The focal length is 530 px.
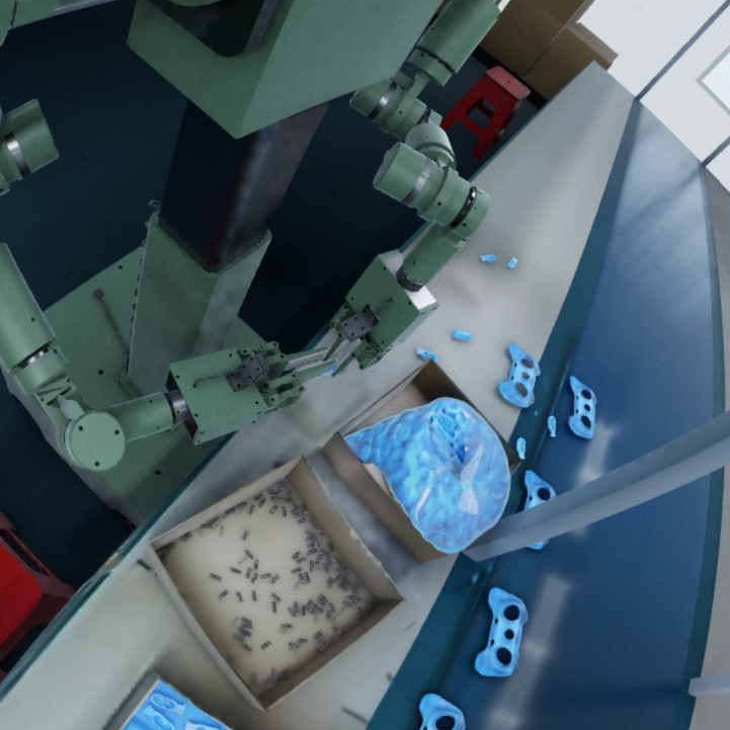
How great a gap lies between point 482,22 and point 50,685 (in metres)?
1.070

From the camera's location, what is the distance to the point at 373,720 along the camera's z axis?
0.626 meters

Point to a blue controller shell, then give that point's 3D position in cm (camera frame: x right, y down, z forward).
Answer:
(512,394), at (29.5, 6.2, 102.6)

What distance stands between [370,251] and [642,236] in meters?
1.102

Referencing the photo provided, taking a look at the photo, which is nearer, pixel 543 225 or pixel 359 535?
pixel 359 535

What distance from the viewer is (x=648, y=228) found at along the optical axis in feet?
6.022

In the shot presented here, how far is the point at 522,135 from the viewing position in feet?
5.572

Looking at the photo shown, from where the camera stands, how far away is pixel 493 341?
3.583 feet

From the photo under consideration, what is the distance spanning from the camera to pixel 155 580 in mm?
608

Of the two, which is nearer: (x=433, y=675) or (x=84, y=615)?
(x=84, y=615)

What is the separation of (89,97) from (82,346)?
1.425 metres

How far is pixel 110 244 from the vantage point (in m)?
1.622

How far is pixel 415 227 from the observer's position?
235.6 cm

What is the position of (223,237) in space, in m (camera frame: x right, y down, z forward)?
(-0.187, -0.162, 0.656)

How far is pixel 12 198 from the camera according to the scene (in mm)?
1506

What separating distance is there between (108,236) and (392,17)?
1487 mm

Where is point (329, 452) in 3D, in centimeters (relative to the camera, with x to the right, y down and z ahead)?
(-5.4, 13.1, 78.3)

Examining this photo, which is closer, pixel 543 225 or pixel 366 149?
pixel 543 225
